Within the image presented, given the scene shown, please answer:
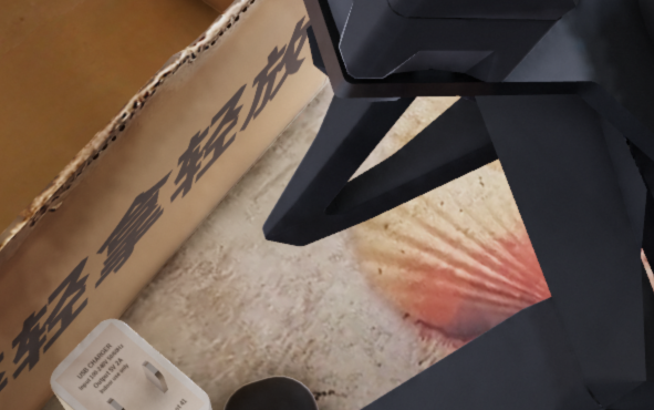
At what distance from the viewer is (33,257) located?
280 millimetres

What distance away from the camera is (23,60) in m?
0.403

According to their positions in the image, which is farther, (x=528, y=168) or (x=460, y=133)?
(x=460, y=133)

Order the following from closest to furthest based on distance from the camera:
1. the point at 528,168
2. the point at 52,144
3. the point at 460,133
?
the point at 528,168
the point at 460,133
the point at 52,144

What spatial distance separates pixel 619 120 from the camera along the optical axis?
172 millimetres

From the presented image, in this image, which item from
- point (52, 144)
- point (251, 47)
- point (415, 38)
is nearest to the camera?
point (415, 38)

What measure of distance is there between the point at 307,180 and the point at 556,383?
3.29 inches

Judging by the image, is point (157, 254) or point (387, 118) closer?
point (387, 118)

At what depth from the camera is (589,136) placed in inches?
7.85

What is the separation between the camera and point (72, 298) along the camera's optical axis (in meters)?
0.321

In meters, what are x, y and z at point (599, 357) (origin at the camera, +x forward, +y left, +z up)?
(0.190, -0.043, -0.024)

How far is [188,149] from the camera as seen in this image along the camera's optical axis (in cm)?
32.6

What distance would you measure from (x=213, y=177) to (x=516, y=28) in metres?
0.225

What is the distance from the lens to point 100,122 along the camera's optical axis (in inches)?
15.50

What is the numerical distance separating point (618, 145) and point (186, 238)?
0.208 metres

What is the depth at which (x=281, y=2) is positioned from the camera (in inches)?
12.47

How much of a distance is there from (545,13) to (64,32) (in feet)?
0.951

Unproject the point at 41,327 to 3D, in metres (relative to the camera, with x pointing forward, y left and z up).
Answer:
(0.313, 0.075, -0.032)

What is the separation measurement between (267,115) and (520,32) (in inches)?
8.95

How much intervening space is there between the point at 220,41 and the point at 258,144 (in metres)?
0.089

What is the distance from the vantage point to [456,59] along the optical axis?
151 mm

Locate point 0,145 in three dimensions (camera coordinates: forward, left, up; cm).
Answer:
(38.9, 10.7, 1.9)
